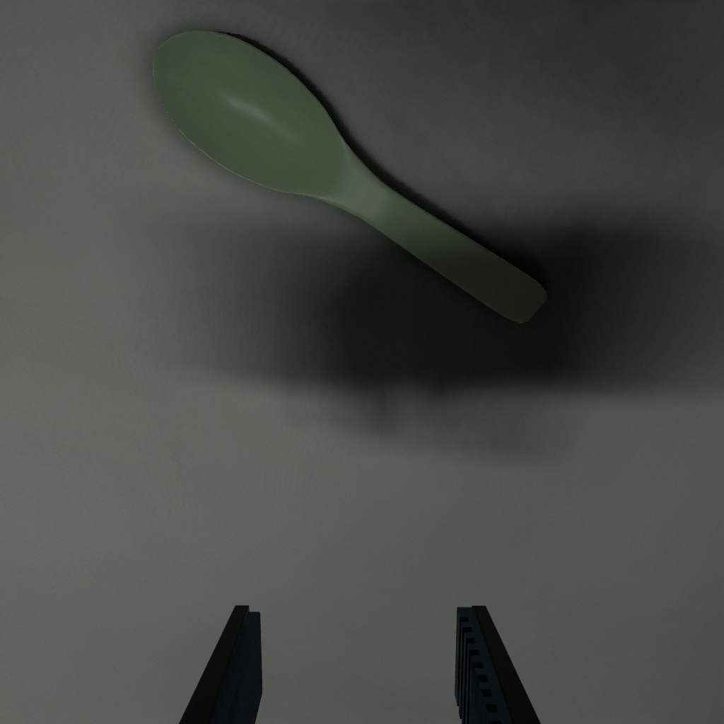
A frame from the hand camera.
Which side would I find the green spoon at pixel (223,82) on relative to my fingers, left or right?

left

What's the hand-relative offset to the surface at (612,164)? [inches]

3.4 in right, then 5.2 in up, then 2.8 in forward

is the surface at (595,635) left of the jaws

no

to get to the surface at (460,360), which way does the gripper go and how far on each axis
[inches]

1.6 in right, then 2.3 in up, then 4.0 in forward

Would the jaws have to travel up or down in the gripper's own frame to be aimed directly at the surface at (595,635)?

down

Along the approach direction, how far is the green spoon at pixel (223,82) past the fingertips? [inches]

2.3 in

